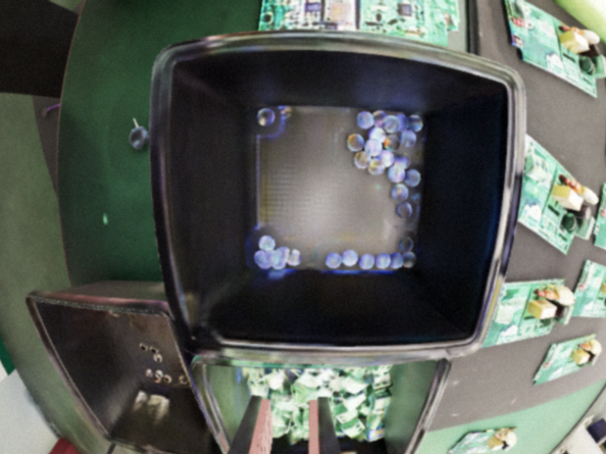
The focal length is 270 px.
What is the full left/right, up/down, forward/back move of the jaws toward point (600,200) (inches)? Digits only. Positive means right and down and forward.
+8.4, -3.7, +1.5
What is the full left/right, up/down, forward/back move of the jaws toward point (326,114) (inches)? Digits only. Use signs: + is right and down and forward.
+0.6, -4.7, +1.5
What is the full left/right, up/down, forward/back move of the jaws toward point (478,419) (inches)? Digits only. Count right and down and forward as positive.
+6.2, +3.9, +2.8
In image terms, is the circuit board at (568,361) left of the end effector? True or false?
False.
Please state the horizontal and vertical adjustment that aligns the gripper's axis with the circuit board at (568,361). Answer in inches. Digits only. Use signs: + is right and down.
+9.8, +2.0
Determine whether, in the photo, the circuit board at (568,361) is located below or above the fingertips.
Above.
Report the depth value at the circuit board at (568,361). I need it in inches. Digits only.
6.2
